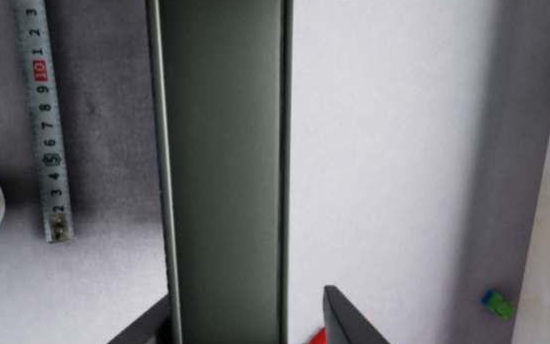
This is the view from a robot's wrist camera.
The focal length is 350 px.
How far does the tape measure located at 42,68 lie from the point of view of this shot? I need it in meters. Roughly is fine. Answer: 0.20
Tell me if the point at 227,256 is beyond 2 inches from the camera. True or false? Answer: True.
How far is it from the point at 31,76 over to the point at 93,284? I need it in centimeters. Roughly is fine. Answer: 13
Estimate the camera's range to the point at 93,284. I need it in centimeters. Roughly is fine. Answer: 24
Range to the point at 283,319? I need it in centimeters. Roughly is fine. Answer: 9
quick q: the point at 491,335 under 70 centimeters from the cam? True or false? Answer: True.
